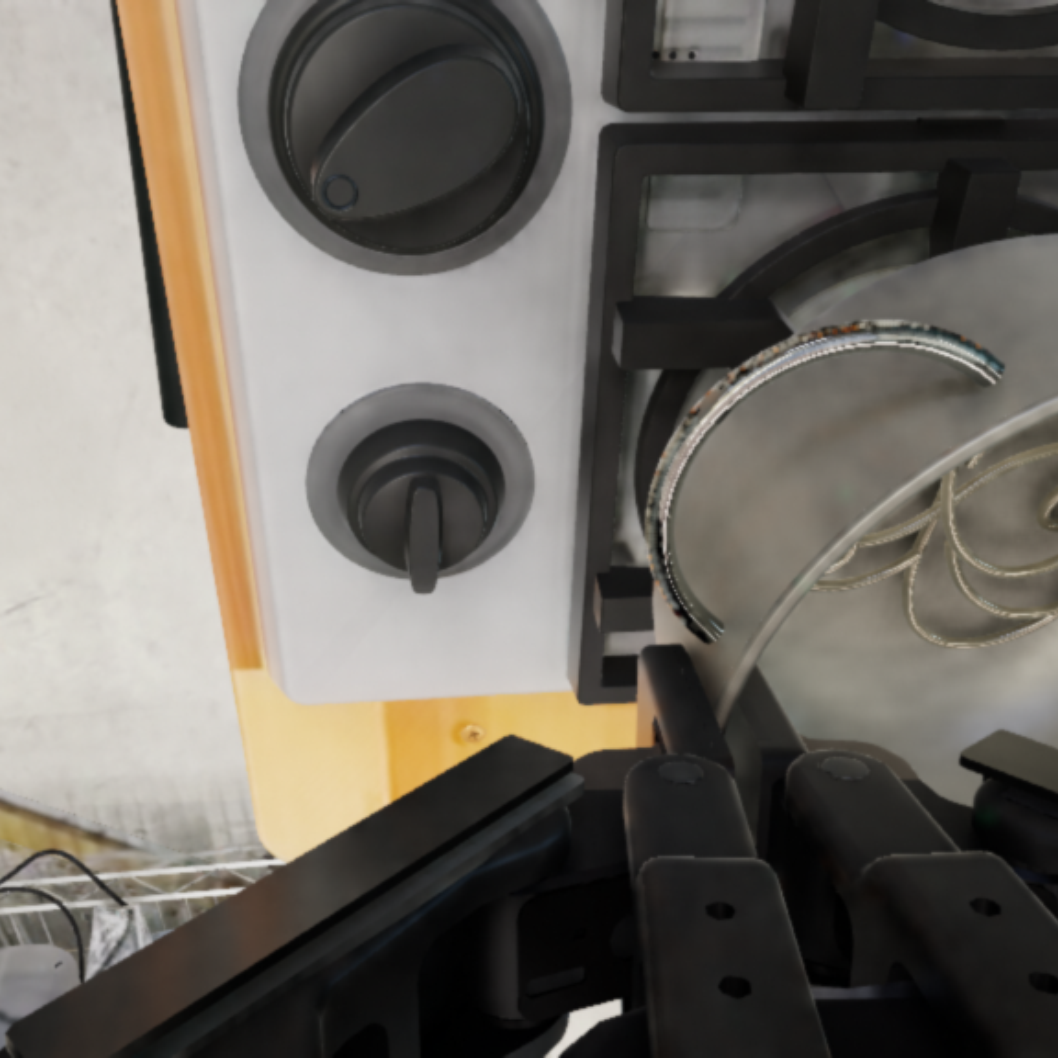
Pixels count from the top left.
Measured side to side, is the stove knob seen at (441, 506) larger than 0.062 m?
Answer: no
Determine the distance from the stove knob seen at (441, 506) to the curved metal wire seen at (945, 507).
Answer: 0.097 m
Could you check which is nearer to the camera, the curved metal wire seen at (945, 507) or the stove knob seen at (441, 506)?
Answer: the curved metal wire
